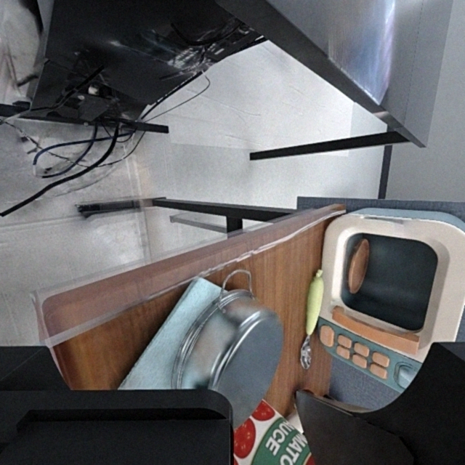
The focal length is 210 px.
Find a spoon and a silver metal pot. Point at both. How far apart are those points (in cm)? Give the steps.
Spoon: at (314, 311), depth ~ 30.1 cm
Silver metal pot: at (240, 371), depth ~ 13.7 cm
Gap in the image plane ~ 11.5 cm
Depth gap = 30.1 - 13.7 = 16.4 cm
Straight-line distance = sqrt(gap in the image plane**2 + depth gap**2) = sqrt(11.5**2 + 16.4**2) = 20.0 cm
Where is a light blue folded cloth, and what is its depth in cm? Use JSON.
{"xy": [189, 309], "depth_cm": 14.2}
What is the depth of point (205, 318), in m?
0.14
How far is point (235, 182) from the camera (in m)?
1.11
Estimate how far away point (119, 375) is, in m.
0.13
